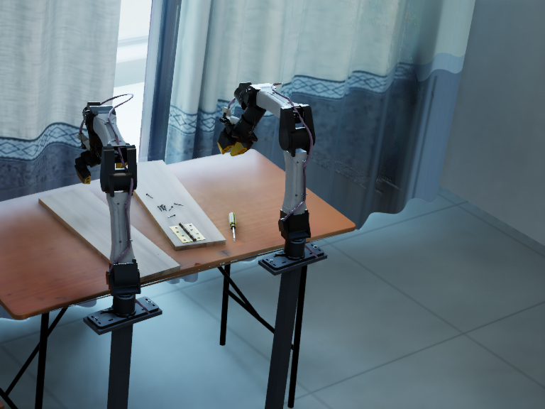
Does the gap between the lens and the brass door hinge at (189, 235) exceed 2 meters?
yes
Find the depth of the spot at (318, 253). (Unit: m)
4.20 meters
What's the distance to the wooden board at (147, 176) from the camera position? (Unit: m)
4.52 meters
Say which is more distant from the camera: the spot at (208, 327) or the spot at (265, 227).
the spot at (208, 327)
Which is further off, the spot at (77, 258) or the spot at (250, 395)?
the spot at (250, 395)
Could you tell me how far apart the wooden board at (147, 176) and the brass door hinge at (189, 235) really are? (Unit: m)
0.41 meters
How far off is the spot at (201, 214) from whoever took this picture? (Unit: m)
4.34 meters
